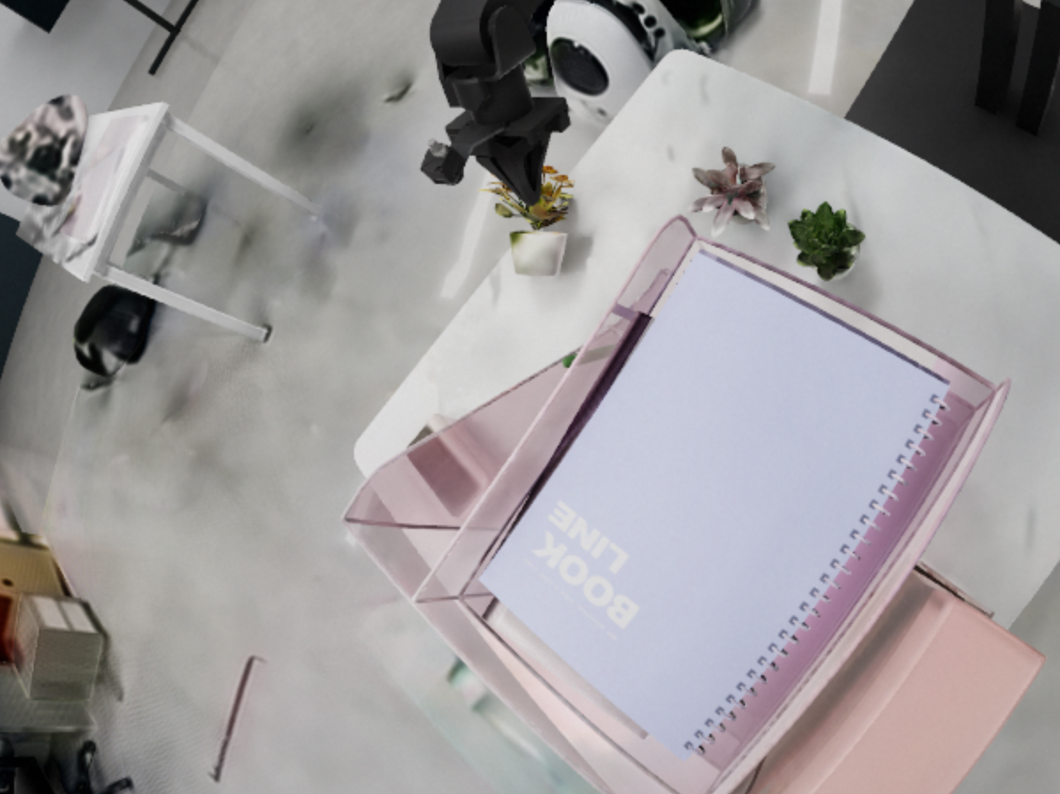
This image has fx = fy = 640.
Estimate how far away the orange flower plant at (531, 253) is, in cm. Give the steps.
True span ≈ 5.7 cm
Edges: (511, 252), (562, 255)
Span in the image = √((562 - 511)² + (255 - 252)²) = 51 px
Depth = focal length × true span / span in the image = 640 × 5.7 / 51 = 71.5 cm
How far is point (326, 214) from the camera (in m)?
2.260
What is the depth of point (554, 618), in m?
0.361
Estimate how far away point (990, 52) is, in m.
0.829
